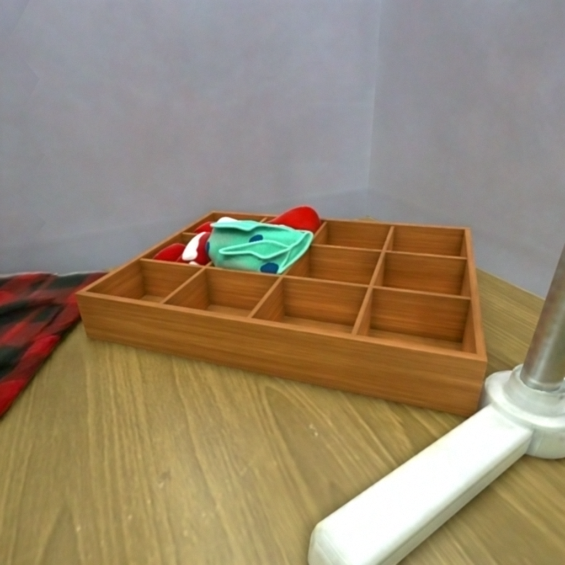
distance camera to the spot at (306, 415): 288 mm.
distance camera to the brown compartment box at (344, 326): 380 mm.
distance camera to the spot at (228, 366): 339 mm.
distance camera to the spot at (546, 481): 234 mm.
